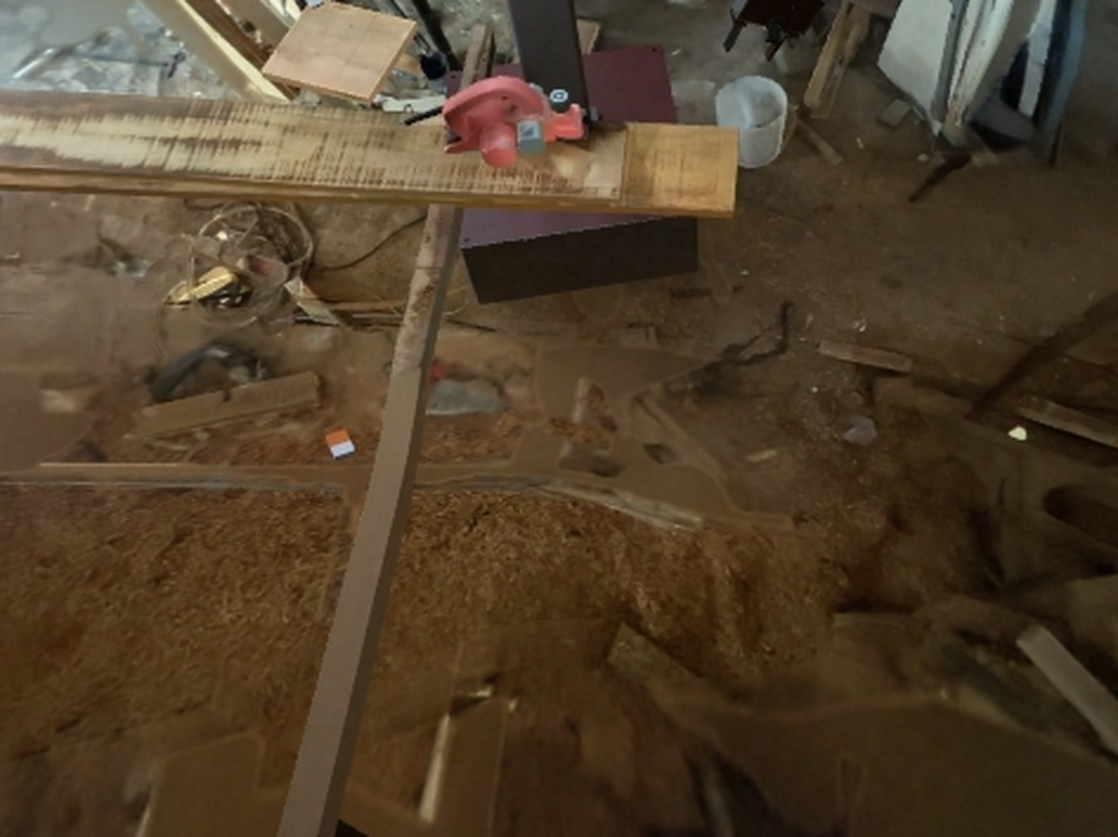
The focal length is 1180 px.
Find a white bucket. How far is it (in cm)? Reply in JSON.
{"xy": [755, 124], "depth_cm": 339.3}
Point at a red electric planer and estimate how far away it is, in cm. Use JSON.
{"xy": [504, 126], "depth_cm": 218.9}
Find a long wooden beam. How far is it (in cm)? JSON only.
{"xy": [358, 618], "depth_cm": 180.0}
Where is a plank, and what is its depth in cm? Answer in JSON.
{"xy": [660, 154], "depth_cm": 226.5}
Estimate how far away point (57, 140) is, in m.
2.264
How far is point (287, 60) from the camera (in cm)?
217.5
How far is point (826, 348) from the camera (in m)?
2.987
